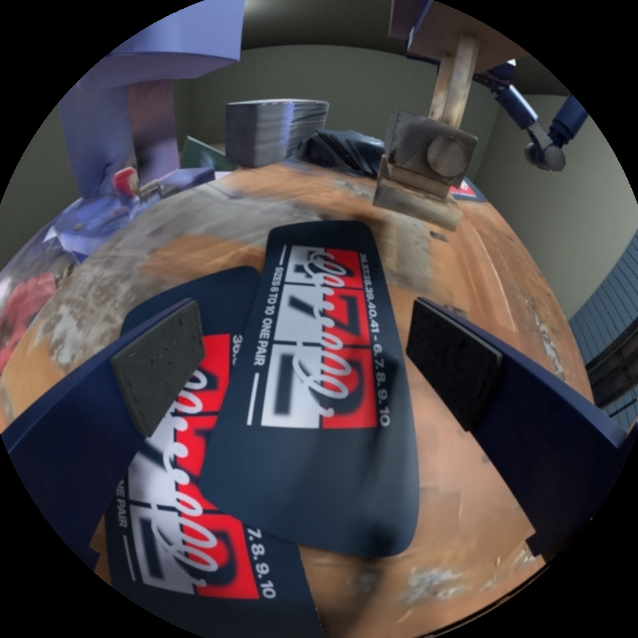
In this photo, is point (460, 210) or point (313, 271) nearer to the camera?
point (460, 210)

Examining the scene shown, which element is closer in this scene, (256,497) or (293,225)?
(256,497)

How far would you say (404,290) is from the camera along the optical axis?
5.61 inches

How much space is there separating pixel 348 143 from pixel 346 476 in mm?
406

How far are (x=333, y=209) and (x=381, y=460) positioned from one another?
0.204 metres

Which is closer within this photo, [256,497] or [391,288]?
[256,497]

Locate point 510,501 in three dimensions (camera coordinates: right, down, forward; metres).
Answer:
(0.094, 0.090, 0.061)

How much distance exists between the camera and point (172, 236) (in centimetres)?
16.0

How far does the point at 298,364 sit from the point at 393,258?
11.2 centimetres

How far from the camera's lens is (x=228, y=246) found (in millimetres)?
154

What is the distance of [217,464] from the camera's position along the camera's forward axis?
67 millimetres

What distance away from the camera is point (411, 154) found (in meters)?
0.092

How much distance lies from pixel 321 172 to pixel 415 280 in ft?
0.762

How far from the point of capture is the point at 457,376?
59mm

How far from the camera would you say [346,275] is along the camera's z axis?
14.0cm

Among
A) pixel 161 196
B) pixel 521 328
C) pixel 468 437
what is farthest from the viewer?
pixel 161 196

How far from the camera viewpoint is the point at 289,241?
0.155m

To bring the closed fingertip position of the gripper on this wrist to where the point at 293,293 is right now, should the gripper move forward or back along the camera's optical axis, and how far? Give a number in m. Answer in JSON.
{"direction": "forward", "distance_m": 0.032}

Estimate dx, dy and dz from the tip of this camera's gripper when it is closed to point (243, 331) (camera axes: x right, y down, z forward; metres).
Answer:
(-0.031, 0.002, 0.016)

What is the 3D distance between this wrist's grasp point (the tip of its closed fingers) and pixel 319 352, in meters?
0.017

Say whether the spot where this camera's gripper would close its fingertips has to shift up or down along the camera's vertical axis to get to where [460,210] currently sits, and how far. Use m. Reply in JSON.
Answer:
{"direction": "up", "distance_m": 0.061}

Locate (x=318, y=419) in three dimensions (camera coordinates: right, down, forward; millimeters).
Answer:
(0, 39, 84)

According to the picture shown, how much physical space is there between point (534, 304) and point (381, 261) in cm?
16.6

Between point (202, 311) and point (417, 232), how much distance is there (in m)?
0.192

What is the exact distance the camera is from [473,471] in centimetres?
7.4

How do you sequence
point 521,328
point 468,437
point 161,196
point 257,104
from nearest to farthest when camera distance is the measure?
point 468,437 → point 521,328 → point 257,104 → point 161,196

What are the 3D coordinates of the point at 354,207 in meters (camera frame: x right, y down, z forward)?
(0.036, -0.111, 0.214)
